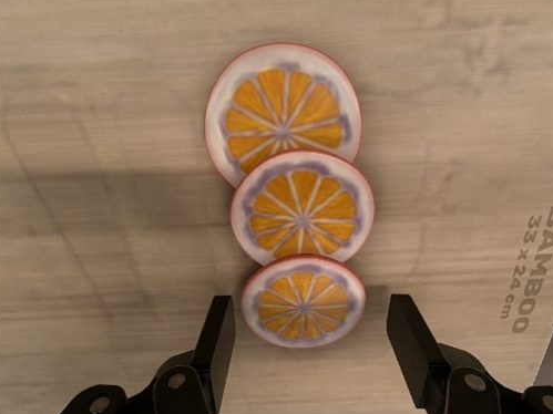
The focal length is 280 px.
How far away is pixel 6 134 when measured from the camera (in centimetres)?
11.2

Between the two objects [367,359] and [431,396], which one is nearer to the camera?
[431,396]

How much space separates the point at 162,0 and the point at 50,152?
2.68 inches

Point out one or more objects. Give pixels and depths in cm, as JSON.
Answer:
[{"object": "orange slice", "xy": [329, 306], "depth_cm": 12.2}]

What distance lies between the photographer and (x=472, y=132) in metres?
0.102

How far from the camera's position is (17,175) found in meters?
0.117

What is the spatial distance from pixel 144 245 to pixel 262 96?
0.258ft

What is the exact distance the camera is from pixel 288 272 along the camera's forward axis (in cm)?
11.5

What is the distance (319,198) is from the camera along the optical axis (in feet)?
0.343

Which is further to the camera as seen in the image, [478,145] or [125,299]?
[125,299]

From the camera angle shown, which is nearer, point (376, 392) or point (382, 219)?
point (382, 219)

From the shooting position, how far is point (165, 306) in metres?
0.135

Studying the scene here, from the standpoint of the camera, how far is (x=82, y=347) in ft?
0.478

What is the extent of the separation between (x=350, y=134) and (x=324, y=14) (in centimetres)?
3.8

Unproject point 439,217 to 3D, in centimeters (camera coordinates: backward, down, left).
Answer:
(-11.3, 0.5, -6.9)

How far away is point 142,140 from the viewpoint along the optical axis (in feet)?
0.360

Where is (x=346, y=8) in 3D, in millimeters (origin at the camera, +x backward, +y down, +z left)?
(-93, -62, -23)

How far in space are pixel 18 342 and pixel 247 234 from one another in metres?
0.135
